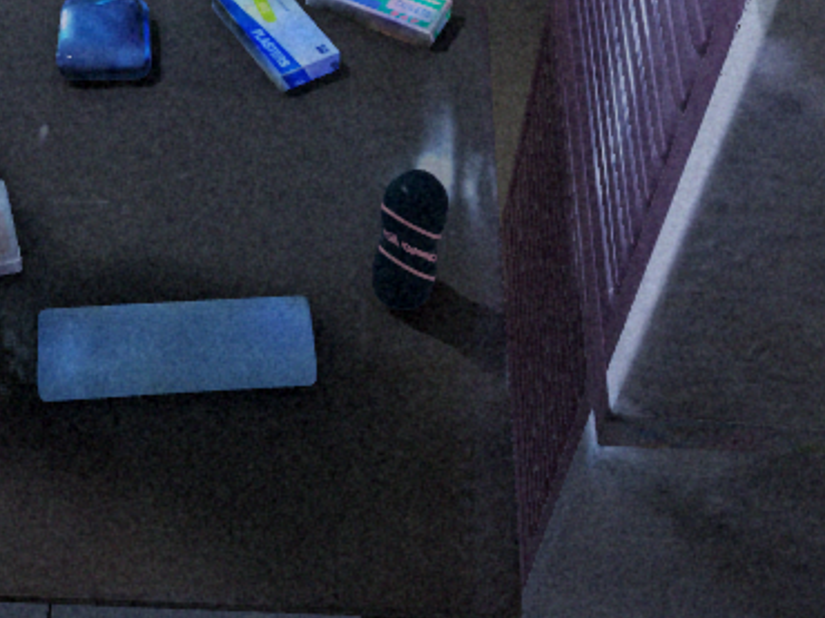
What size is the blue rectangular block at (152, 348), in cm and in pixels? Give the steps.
Physical span ≈ 16.7 cm
Edge pixels: (38, 355), (314, 340)
Apparent span = √((314 − 38)² + (355 − 340)²) = 276 px
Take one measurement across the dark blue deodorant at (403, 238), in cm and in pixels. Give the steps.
Physical span ≈ 3.3 cm
Edge pixels: (381, 235), (436, 243)
Apparent span = √((436 − 381)² + (243 − 235)²) = 56 px
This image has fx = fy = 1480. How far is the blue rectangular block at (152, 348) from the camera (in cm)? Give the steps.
Distance = focal length × physical span / apparent span = 1480 × 16.7 / 276 = 89.6 cm
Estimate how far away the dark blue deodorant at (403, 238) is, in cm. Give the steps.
Distance = focal length × physical span / apparent span = 1480 × 3.3 / 56 = 87.2 cm
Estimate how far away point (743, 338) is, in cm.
84.8
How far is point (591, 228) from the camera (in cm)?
101.3
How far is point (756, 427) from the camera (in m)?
0.926
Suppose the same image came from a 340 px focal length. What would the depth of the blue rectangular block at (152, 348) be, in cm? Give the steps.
Distance = focal length × physical span / apparent span = 340 × 16.7 / 276 = 20.6 cm
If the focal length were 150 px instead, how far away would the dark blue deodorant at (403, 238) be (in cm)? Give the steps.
Distance = focal length × physical span / apparent span = 150 × 3.3 / 56 = 8.8 cm
